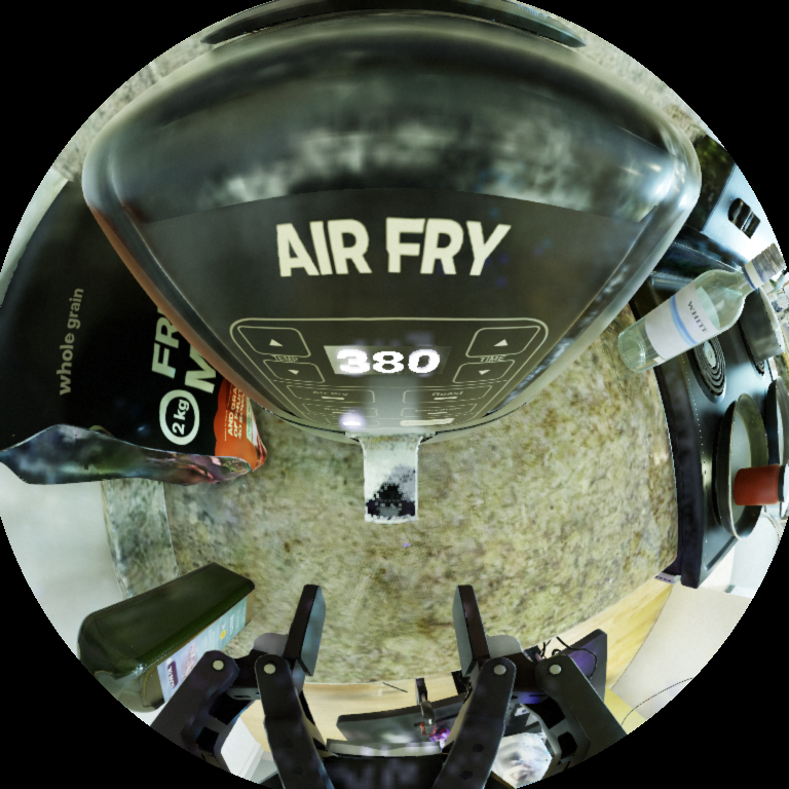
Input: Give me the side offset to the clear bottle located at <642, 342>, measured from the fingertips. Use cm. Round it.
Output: 36 cm right.
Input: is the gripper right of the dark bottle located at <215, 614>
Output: Yep.
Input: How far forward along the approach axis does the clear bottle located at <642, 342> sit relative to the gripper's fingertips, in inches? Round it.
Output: 9 in.
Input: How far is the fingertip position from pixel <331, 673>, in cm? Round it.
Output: 32 cm.
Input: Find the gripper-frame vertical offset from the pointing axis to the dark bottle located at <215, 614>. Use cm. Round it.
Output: 14 cm down.
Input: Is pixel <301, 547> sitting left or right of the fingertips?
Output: Left.
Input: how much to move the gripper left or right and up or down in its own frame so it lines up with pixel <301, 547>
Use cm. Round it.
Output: 10 cm left, 13 cm down.
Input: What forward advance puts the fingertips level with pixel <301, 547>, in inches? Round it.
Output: 6 in.
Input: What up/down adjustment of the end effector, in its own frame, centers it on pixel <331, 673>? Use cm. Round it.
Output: 30 cm down.
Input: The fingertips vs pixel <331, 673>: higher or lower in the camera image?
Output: Higher.
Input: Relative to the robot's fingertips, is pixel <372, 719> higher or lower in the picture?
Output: Lower.
